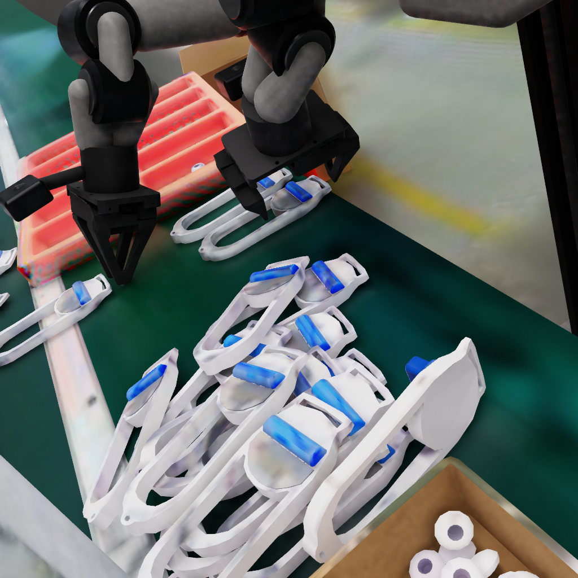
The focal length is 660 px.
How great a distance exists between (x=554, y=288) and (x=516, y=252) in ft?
0.609

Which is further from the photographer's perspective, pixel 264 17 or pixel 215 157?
pixel 215 157

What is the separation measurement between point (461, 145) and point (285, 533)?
6.873 ft

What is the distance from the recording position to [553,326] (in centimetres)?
44.2

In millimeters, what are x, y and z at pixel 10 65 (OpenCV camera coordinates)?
(-928, -744, 2188)

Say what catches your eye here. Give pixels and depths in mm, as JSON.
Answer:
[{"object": "buckle", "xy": [280, 289], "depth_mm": 547}]

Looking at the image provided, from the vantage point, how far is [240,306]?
1.859ft

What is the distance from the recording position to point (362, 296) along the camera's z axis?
54.4cm

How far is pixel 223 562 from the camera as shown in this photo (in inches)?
14.82

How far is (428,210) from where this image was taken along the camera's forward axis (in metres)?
2.064

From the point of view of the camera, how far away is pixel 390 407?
36.7 cm

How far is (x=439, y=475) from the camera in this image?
0.324 meters

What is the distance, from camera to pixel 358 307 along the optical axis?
535mm

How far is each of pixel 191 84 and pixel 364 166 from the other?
1417 millimetres

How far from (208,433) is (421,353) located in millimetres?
161

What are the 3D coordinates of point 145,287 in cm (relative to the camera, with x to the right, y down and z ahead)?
(-15.2, -0.1, 69.4)

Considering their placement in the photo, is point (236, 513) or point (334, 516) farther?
point (236, 513)

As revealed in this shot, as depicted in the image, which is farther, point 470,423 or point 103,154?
point 103,154
